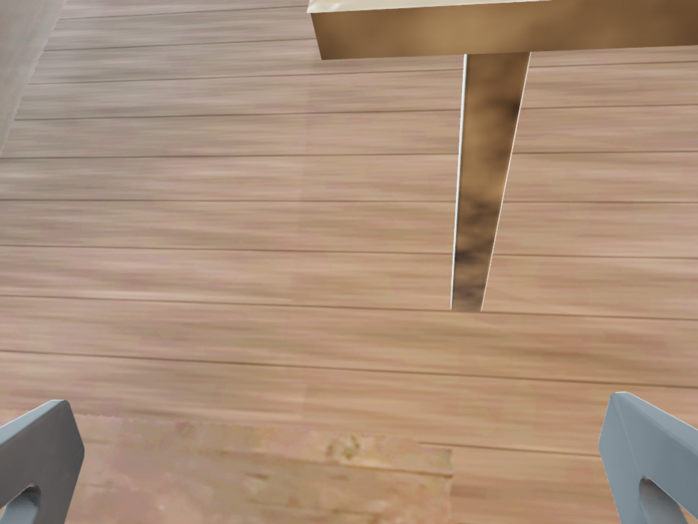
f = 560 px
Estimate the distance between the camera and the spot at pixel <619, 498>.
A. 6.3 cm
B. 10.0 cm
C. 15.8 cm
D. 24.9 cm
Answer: B
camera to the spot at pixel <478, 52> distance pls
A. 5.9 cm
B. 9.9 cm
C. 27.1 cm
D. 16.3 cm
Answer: C
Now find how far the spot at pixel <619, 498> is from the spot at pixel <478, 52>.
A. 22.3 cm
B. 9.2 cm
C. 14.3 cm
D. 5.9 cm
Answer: A
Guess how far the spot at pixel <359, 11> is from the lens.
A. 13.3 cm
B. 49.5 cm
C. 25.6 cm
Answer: C
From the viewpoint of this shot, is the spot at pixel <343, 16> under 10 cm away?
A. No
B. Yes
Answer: A
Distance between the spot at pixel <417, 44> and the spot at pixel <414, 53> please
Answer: 0.6 cm
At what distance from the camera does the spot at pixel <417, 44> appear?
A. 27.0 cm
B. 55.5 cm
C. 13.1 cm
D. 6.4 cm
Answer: A
